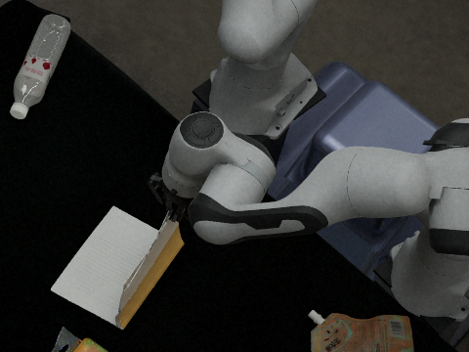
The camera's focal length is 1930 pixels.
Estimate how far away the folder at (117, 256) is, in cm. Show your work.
Real span ≈ 15.6 cm
Endpoints: (89, 236), (155, 283)
Span in the image = √((155 − 89)² + (283 − 236)²) = 81 px
Distance from the camera = focal length × real span ÷ span in the image = 1930 × 15.6 ÷ 81 = 371.7 cm
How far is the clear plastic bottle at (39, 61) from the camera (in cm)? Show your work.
Real span ≈ 6.0 cm
Endpoints: (26, 55), (55, 68)
Span in the image = √((55 − 26)² + (68 − 55)²) = 32 px
Distance from the camera = focal length × real span ÷ span in the image = 1930 × 6.0 ÷ 32 = 361.9 cm
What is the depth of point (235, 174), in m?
3.134
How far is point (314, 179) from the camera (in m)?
3.013
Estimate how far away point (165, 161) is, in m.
3.236
